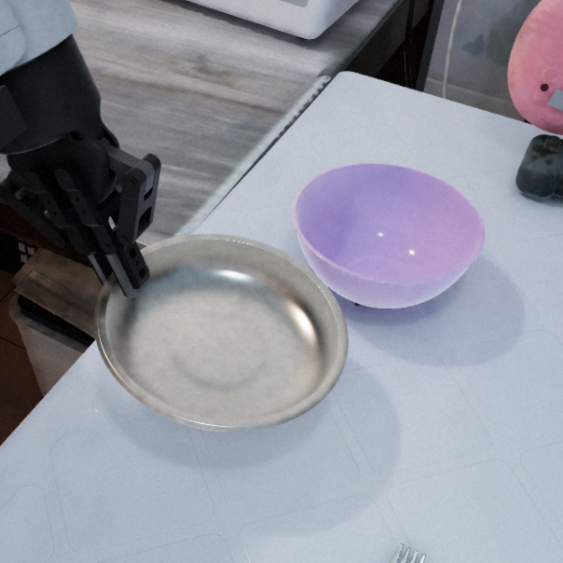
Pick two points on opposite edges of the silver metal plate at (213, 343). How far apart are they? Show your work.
Real size ≈ 16.6 cm
Edge pixels: (95, 332), (347, 332)
Size in pixels = 347 − 95 = 252 px
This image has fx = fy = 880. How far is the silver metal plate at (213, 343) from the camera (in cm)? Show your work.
Depth = focal length × real size ÷ size in pixels = 880 × 16.6 ÷ 252 = 58.0 cm
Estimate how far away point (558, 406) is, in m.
0.653
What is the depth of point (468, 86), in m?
1.479
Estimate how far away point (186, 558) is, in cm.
54.4
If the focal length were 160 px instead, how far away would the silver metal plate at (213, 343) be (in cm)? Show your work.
Depth = focal length × real size ÷ size in pixels = 160 × 16.6 ÷ 252 = 10.5 cm
